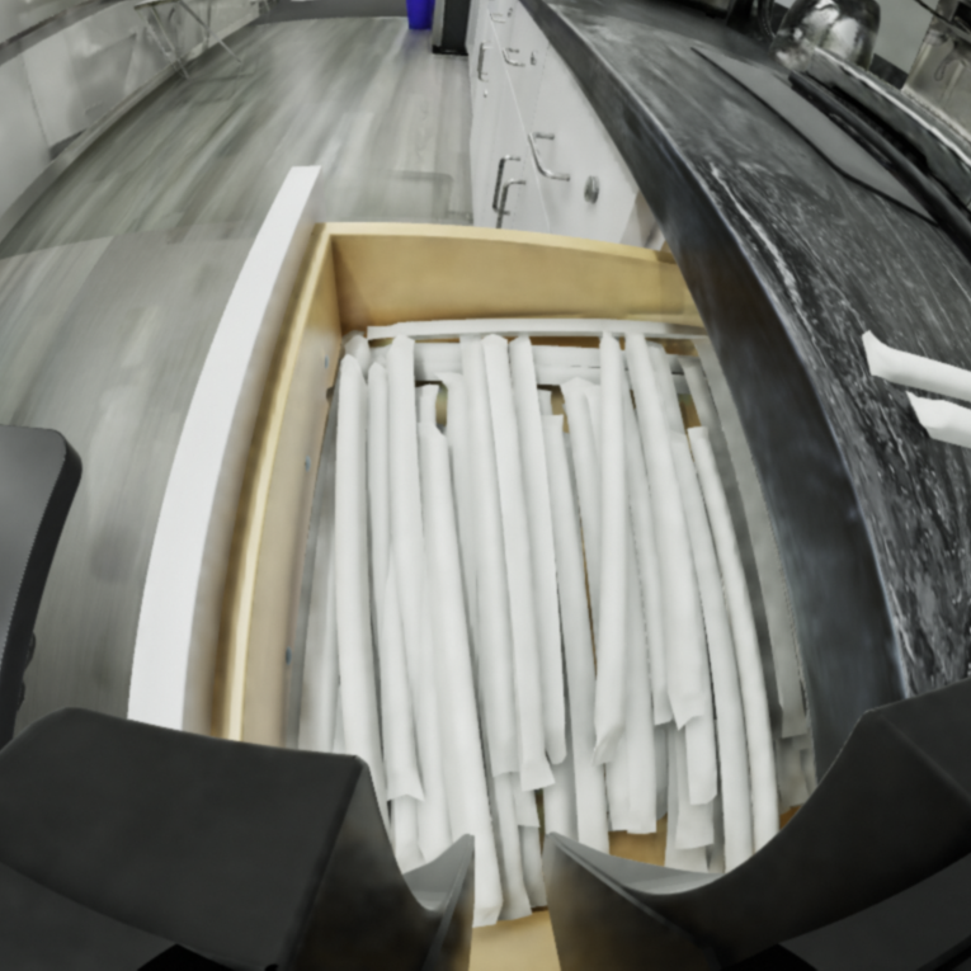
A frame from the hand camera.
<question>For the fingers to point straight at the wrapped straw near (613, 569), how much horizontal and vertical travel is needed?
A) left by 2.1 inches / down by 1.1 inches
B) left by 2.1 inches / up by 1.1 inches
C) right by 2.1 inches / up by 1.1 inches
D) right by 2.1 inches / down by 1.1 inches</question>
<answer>C)</answer>
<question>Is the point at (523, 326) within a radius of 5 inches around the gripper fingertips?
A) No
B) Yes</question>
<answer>A)</answer>
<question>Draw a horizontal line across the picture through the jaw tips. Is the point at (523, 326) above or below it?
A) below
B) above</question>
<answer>B)</answer>
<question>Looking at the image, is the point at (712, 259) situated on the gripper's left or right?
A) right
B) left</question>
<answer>A)</answer>
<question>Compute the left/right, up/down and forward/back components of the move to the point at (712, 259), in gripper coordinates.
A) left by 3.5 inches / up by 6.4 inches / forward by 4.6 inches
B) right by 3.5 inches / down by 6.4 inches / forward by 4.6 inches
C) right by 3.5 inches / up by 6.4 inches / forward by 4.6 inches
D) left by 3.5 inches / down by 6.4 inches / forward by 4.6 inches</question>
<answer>C)</answer>
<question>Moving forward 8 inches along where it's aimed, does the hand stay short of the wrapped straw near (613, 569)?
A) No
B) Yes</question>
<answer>A)</answer>
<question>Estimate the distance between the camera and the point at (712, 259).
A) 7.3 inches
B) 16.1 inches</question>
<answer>A)</answer>
